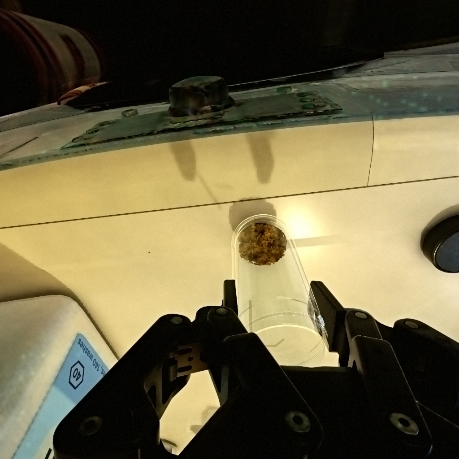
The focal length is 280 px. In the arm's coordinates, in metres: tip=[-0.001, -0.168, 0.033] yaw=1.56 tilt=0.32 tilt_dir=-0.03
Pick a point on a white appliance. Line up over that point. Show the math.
White appliance: at (423, 126)
Going straight down, the gripper lands at: (261, 243)
Offset right in the image ≈ 0.103 m
Offset up in the image ≈ 0.086 m
Image right, in the arm's axes = (cos(yaw), sin(yaw)) = (cos(1.56), sin(1.56)) = (0.011, 1.000)
Image up, in the arm's axes = (-sin(yaw), cos(yaw)) = (-1.000, 0.011)
Move = offset right × image right + offset up × image up = 0.103 × (0.011, 1.000) + 0.086 × (-1.000, 0.011) = (-0.085, 0.104) m
New position = tip + move = (-0.001, -0.168) + (-0.085, 0.104) = (-0.086, -0.064) m
Distance to move = √((-0.085)² + 0.104²) = 0.134 m
Lined up before the move (within 0.02 m)? 0.134 ≥ 0.02, so no
